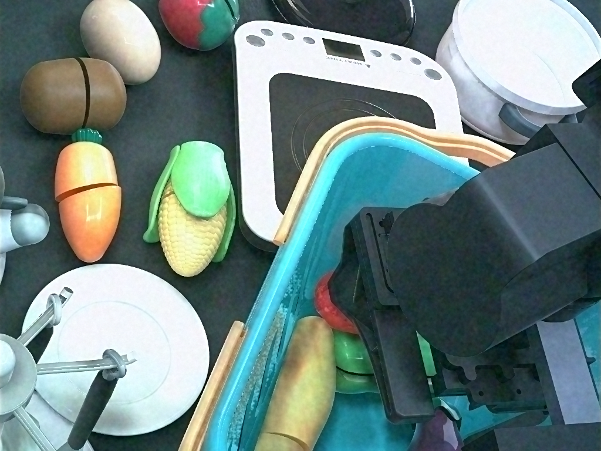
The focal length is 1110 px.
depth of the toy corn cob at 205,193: 61 centimeters.
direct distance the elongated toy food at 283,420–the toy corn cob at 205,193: 13 centimeters.
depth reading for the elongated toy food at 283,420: 56 centimeters.
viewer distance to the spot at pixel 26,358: 36 centimeters.
